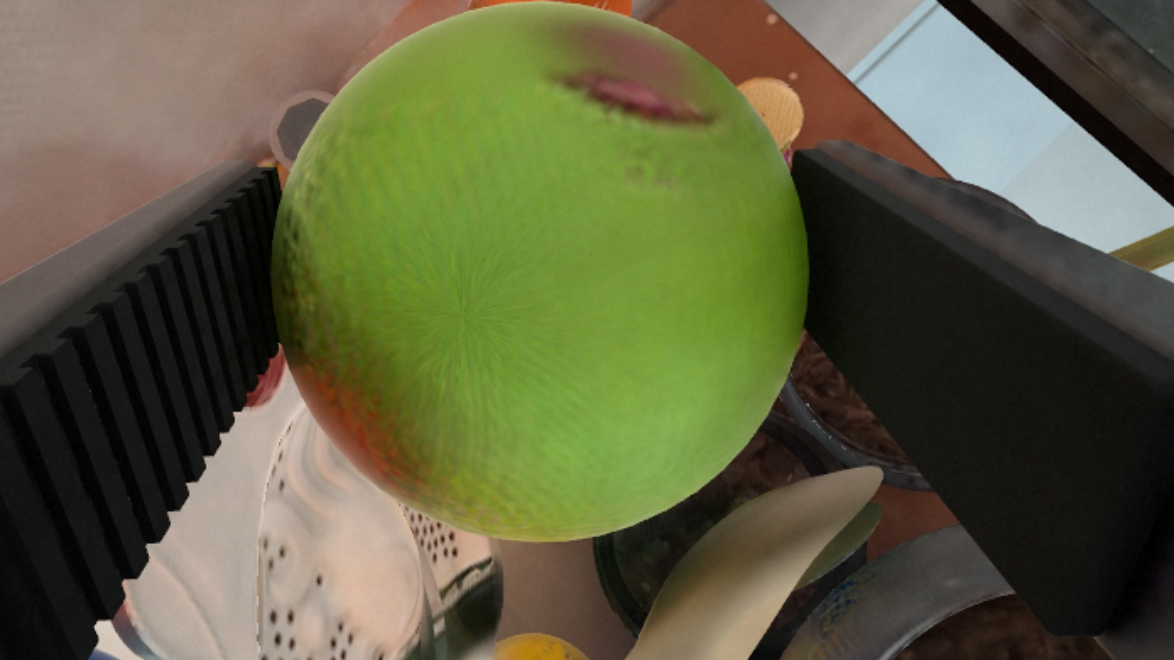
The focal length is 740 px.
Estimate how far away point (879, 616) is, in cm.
22.1
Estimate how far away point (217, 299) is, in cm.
7.6
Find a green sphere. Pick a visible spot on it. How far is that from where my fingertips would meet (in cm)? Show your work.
Where the fingertips would meet: pixel (536, 212), depth ≈ 10.9 cm
Green sphere: pixel (583, 213), depth ≈ 6.8 cm
Ahead = object depth − fingertip depth = 6.8 − 10.9 = -4.1 cm
Right of the fingertips ≈ 0.4 cm
Down from the fingertips ≈ 0.8 cm
Straight-line distance = √(ahead² + right² + down²) = √((-4.1)² + 0.4² + 0.8²) = 4.2 cm
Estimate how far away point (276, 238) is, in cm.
8.6
